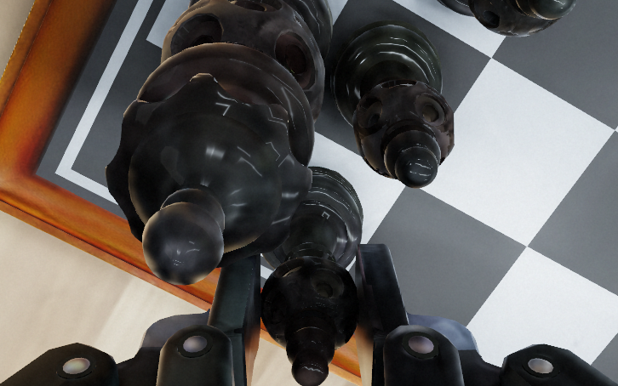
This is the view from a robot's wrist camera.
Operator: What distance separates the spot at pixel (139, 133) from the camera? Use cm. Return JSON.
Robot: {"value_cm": 10.1}
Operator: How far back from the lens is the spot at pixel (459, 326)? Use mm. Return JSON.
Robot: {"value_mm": 145}
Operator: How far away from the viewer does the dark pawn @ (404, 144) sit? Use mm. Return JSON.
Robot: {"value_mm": 145}
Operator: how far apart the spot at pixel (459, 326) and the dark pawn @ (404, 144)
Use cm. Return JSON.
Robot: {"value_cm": 3.5}
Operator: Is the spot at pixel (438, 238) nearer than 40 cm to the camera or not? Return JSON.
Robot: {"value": true}
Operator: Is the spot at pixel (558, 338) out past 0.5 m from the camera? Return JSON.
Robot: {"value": false}
